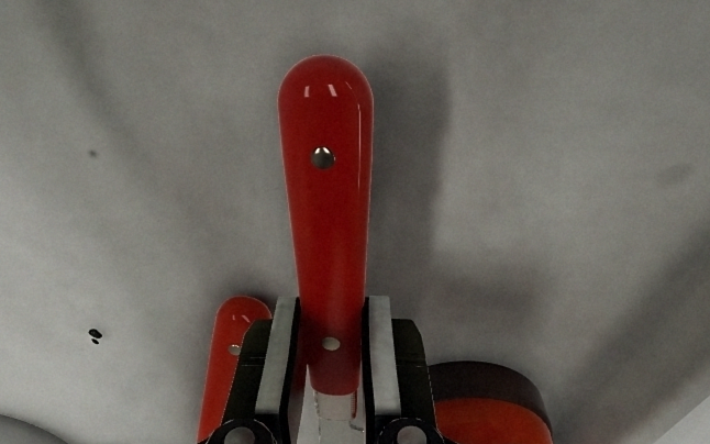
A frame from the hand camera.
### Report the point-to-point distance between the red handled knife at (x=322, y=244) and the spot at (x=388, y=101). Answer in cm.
4

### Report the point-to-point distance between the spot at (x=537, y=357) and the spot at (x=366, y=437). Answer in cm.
10

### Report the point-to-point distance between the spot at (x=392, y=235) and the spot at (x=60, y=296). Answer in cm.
11

